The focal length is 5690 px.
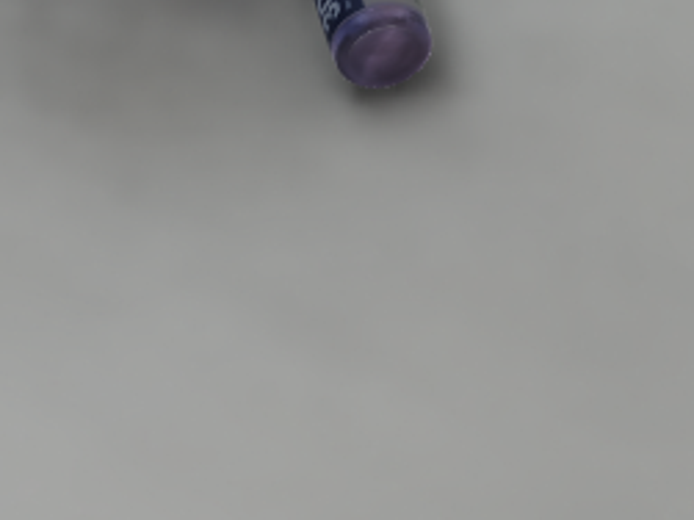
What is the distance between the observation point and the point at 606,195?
2.60 meters

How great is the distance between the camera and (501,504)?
2.48m

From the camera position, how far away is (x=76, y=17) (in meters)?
2.69

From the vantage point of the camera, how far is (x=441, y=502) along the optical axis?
2487mm

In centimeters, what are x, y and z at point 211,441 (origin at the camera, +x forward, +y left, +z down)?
(251.5, 6.0, 8.0)

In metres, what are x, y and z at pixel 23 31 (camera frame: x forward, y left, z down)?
(2.682, 0.152, -0.108)

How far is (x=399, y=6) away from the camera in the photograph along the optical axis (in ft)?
8.60

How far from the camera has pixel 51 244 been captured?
2.59 meters

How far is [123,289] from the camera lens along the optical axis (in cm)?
257.5

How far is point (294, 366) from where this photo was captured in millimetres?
2541

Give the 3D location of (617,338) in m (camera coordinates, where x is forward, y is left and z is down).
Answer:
(2.544, -0.121, 0.035)

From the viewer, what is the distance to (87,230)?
8.525 feet
